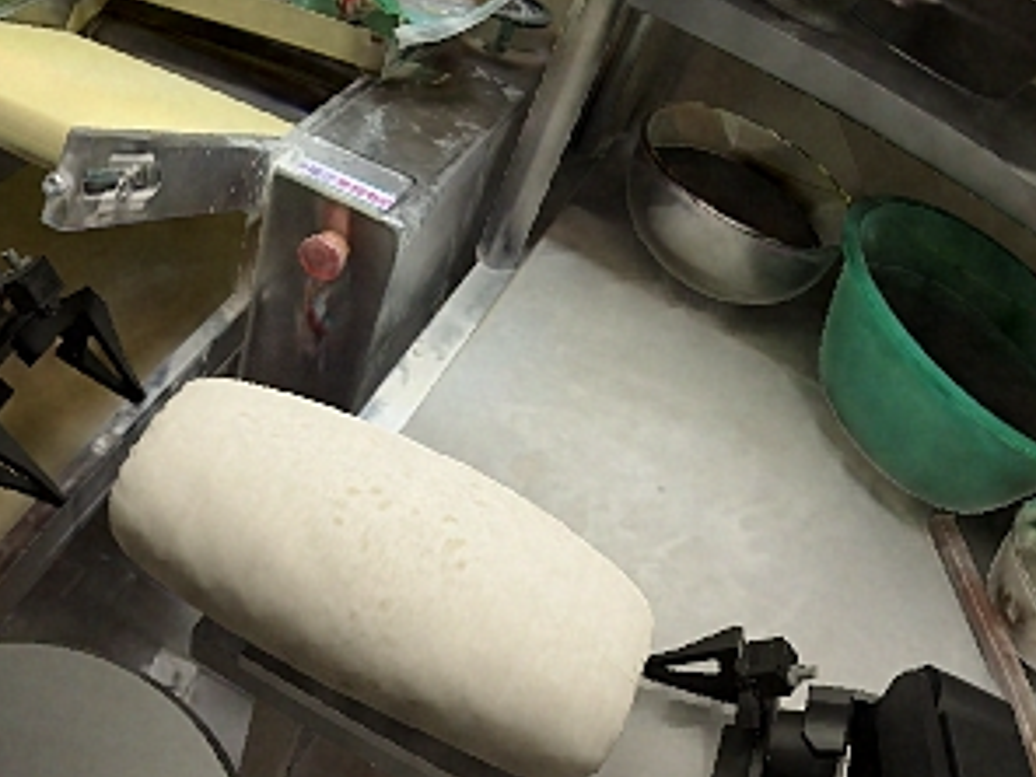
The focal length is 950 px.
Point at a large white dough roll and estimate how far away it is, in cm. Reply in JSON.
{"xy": [239, 481], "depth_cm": 51.9}
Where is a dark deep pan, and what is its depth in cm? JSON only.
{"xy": [950, 1], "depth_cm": 66.7}
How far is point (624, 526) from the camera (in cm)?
72.7
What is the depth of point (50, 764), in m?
0.22
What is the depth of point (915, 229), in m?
0.93
